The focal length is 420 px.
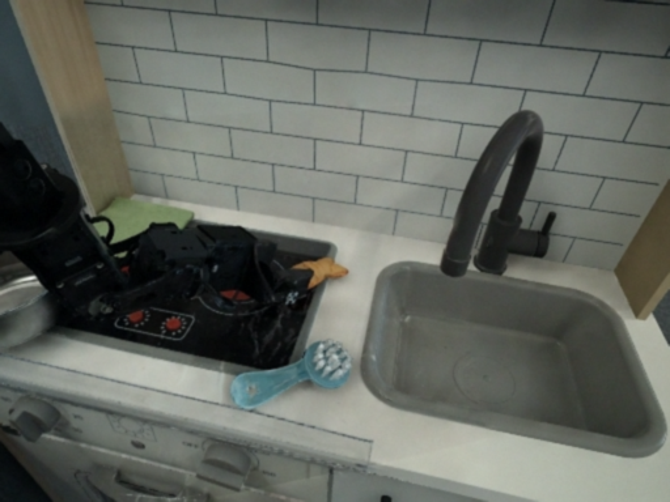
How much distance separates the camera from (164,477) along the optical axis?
417 millimetres

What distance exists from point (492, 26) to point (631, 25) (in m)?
0.107

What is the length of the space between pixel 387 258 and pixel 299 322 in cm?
14.1

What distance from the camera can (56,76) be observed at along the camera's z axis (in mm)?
409

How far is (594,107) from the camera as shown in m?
0.385

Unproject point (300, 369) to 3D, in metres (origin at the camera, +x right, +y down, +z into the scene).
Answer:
(-0.028, 0.095, 0.341)

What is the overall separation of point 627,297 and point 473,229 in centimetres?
24.5

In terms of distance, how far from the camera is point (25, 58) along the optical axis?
0.511 m

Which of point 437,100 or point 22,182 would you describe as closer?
point 22,182

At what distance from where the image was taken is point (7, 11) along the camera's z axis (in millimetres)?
479

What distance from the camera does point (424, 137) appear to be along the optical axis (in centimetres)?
43.6

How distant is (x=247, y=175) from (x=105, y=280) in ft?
0.923

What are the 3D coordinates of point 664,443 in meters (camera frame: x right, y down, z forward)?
(0.250, 0.147, 0.322)

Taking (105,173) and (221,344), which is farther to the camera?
(105,173)

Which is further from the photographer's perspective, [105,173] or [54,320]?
[105,173]

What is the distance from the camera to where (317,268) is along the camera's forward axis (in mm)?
425

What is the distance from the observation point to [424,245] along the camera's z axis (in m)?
0.505
